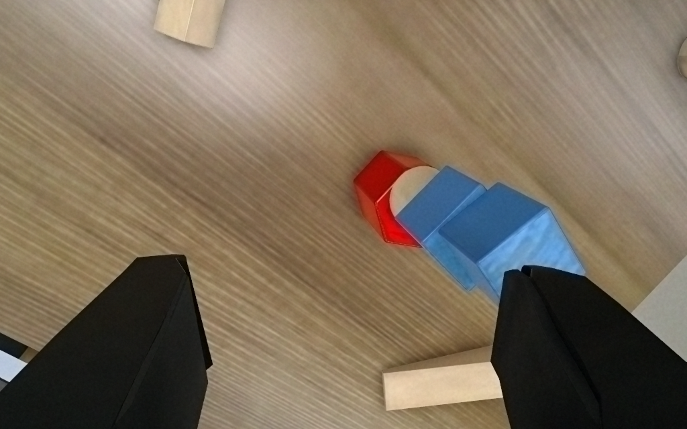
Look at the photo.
How far off is the spot at pixel 371,402 from whoever took this picture? (Unit: centimeters) Around 32.6 centimeters
How far does the spot at pixel 484,74 sit from the blue block located at 463,191? (Unit: centimeters) Around 11.5 centimeters
How much distance separates the camera from the red hexagonal block located at 375,181? (Unit: centimeters) Around 25.2 centimeters
please estimate depth for the blue block located at 463,191
(Unit: centimeters) Around 18.4 centimeters
The spot at pixel 573,269 — depth? (Unit: centimeters) Around 16.3 centimeters
